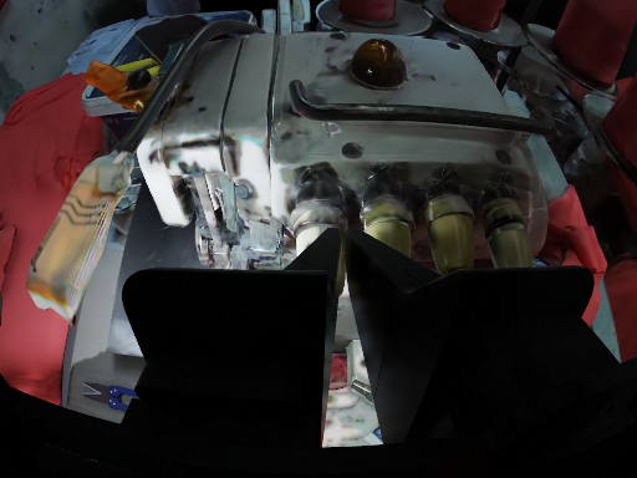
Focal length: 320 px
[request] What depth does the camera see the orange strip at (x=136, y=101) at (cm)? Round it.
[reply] I'd estimate 11 centimeters.
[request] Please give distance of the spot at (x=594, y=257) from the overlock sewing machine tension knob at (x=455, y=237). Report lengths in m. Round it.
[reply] The distance is about 0.35 meters.
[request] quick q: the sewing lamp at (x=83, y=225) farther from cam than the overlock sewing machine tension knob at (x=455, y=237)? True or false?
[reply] false
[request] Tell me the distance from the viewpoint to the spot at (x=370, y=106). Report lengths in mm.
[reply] 100 millimeters, roughly.
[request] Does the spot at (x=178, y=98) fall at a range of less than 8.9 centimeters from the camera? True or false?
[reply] false
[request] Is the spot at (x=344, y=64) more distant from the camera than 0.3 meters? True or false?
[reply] false
